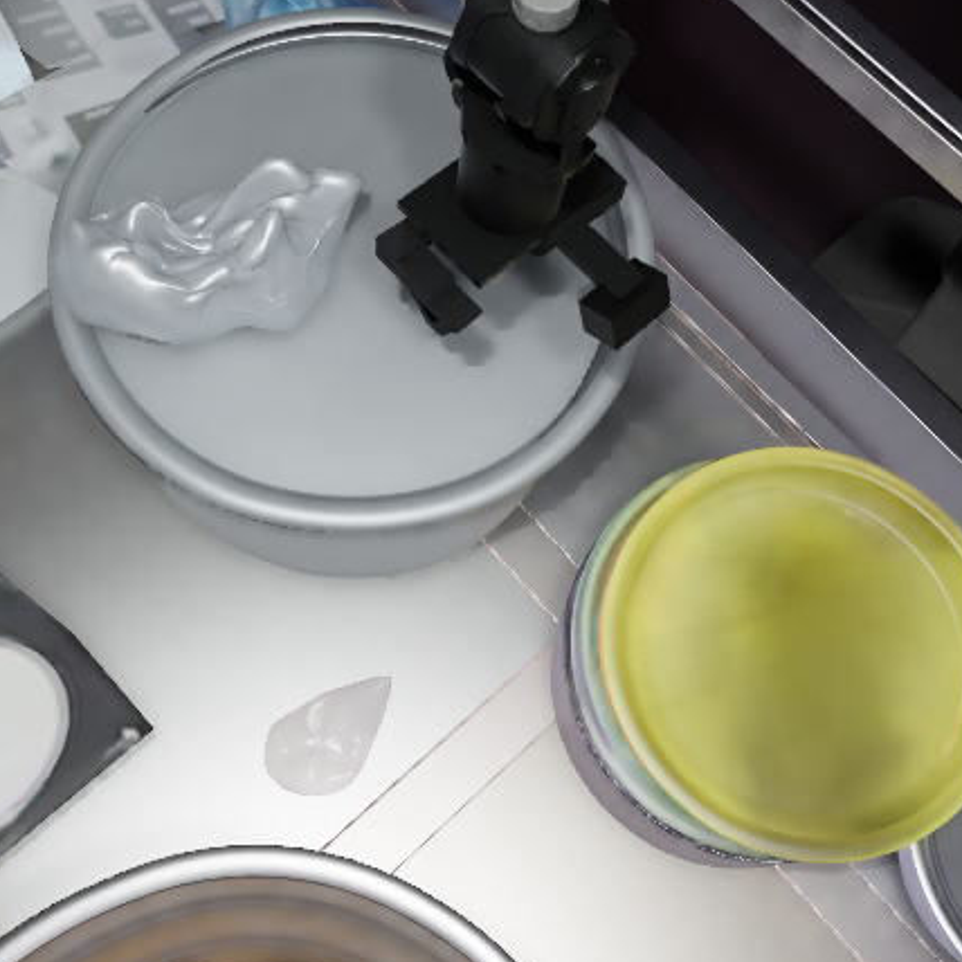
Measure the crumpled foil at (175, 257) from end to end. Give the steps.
Actual size ≈ 17.0 cm
Edges: (58, 273), (339, 236)
Size in the image = √((339 − 58)² + (273 − 236)²) = 283 px
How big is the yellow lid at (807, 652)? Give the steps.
Actual size ≈ 25.4 cm
Edges: (656, 501), (961, 806)
Size in the image = √((961 − 656)² + (806 − 501)²) = 431 px
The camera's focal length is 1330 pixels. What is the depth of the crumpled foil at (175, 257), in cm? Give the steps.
Depth = focal length × actual size / size in the image = 1330 × 17.0 / 283 = 79.9 cm
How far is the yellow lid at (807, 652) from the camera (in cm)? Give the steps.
Depth = focal length × actual size / size in the image = 1330 × 25.4 / 431 = 78.4 cm
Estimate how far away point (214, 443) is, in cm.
79.7
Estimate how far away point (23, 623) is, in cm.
88.4
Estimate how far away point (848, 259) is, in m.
1.578
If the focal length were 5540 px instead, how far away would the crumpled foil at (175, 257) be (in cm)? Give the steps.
Depth = focal length × actual size / size in the image = 5540 × 17.0 / 283 = 332.8 cm
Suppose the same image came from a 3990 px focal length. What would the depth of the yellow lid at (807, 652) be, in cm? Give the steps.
Depth = focal length × actual size / size in the image = 3990 × 25.4 / 431 = 235.1 cm
